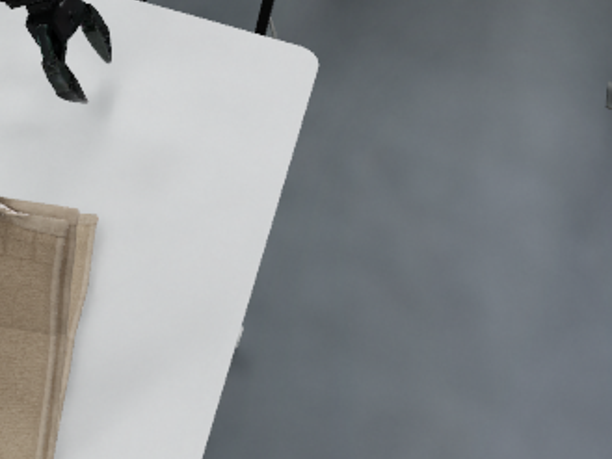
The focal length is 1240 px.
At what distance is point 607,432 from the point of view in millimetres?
2680

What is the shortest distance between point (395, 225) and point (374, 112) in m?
0.36

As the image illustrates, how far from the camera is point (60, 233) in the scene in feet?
4.16

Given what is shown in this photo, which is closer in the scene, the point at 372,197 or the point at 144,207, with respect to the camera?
the point at 144,207

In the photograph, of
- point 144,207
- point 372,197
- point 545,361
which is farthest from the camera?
point 372,197

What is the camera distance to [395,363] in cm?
267.6

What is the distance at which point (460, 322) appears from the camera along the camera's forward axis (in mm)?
2782

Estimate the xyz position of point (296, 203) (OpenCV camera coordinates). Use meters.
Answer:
(-0.022, -0.061, 2.901)

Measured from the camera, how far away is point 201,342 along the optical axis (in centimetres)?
165.8

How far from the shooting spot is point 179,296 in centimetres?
169.8

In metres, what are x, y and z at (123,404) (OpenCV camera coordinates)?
(-0.233, 0.224, 1.575)

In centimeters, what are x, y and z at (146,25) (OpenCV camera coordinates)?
(-26.2, -33.5, 202.4)

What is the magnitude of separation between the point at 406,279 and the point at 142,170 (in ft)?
3.68

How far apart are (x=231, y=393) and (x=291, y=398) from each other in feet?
0.41

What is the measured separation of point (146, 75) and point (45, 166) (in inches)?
9.95

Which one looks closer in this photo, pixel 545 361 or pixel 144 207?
pixel 144 207

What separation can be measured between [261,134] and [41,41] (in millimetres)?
370

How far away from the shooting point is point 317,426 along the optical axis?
2.54 meters

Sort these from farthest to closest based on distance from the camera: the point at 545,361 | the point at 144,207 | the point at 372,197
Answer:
the point at 372,197, the point at 545,361, the point at 144,207

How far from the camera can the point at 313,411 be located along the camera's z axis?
8.387 ft

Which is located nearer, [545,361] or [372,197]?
[545,361]

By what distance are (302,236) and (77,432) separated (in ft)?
4.44

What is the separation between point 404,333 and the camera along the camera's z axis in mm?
2730
